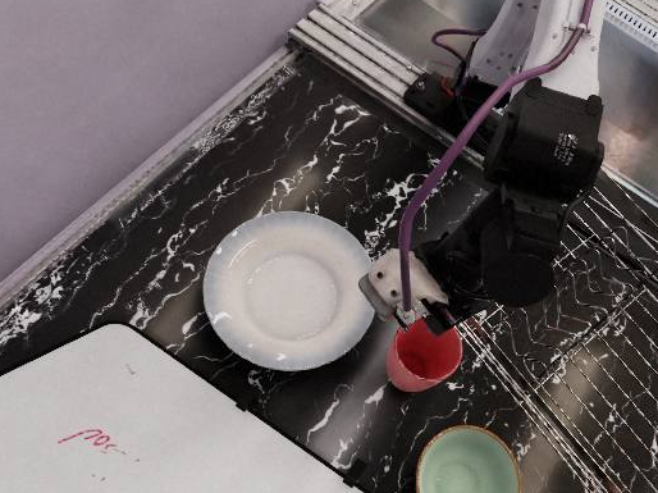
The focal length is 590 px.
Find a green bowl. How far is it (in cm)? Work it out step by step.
Pixel: (476, 487)
Edges: (415, 484), (522, 484)
Apparent size = 522 - 415 = 107 px
Actual size ~ 12.2 cm
Depth = focal length * actual size / apparent size = 590 * 12.2 / 107 = 67.3 cm
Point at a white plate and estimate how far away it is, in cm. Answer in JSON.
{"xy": [292, 299], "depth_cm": 75.8}
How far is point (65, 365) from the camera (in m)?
0.612
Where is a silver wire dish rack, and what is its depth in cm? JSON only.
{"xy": [538, 398], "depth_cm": 65.8}
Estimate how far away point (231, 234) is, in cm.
73.9
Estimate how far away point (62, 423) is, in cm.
55.6
